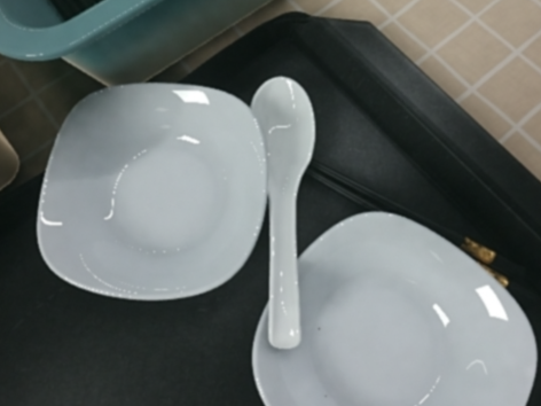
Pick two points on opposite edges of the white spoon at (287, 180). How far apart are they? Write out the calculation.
Actual span ≈ 15.5 cm
Opposite edges: (279, 76), (300, 340)
Span in the image = √((300 - 279)² + (340 - 76)²) = 265 px
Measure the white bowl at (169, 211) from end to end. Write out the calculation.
Actual span ≈ 12.6 cm
Opposite edges: (44, 177), (265, 205)
Span in the image = √((265 - 44)² + (205 - 177)²) = 223 px
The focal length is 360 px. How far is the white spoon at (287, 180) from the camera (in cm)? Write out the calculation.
Distance from the camera = focal length · actual span / span in the image = 360 · 15.5 / 265 = 21.1 cm
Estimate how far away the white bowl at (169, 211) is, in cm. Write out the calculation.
Distance from the camera = focal length · actual span / span in the image = 360 · 12.6 / 223 = 20.3 cm
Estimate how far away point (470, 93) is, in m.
0.250
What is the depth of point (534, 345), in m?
0.172
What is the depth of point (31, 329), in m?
0.207
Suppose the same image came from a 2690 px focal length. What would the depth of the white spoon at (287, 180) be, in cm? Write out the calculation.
Distance from the camera = focal length · actual span / span in the image = 2690 · 15.5 / 265 = 157.3 cm
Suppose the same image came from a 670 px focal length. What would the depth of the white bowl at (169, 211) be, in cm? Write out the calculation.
Distance from the camera = focal length · actual span / span in the image = 670 · 12.6 / 223 = 37.9 cm
